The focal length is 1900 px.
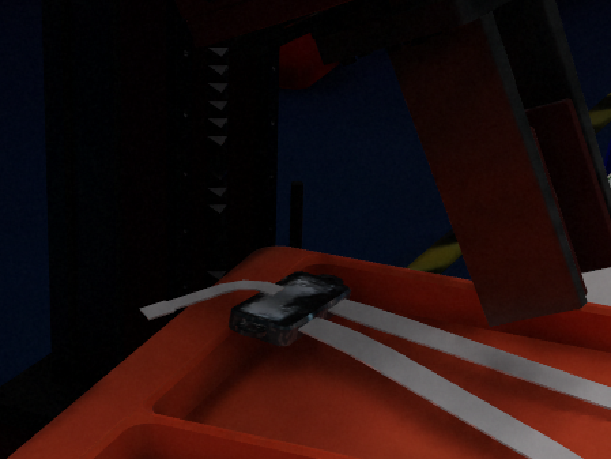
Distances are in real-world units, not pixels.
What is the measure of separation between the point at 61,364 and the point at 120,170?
173 millimetres

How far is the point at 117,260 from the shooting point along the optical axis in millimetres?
1319

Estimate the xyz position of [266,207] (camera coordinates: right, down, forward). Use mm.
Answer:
(-28, -15, 1358)

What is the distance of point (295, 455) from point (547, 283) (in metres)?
0.071

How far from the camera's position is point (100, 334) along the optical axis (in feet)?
4.412

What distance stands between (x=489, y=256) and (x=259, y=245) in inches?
37.00

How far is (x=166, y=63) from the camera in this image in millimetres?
1212

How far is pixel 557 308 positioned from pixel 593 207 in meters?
0.032

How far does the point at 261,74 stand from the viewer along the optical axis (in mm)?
1324

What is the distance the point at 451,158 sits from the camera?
0.430m

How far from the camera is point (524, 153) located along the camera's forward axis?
1.382ft

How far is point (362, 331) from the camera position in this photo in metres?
0.491

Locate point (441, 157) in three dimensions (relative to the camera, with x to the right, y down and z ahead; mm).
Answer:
(31, -16, 431)

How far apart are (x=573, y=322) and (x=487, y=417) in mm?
64

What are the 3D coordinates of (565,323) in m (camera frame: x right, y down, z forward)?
(0.067, 0.024, 0.486)

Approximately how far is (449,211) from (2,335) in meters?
1.878

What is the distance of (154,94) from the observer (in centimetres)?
122.1

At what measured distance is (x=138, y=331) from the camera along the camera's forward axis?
1.290 m
